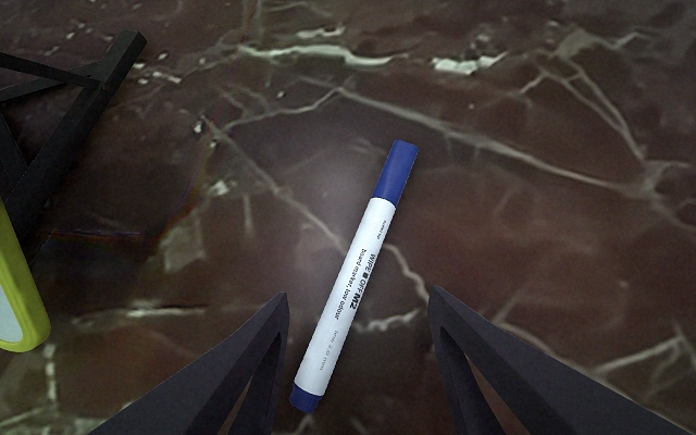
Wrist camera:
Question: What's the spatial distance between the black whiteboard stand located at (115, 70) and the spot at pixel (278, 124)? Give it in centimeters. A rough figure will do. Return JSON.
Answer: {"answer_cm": 12}

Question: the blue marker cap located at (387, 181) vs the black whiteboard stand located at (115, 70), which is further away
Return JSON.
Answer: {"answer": "black whiteboard stand"}

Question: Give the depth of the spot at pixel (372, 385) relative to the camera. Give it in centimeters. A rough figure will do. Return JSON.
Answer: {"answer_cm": 14}

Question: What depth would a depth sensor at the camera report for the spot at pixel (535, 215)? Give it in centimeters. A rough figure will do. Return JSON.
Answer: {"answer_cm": 16}

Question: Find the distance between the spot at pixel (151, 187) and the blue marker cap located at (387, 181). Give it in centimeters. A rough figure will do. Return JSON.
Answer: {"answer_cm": 15}

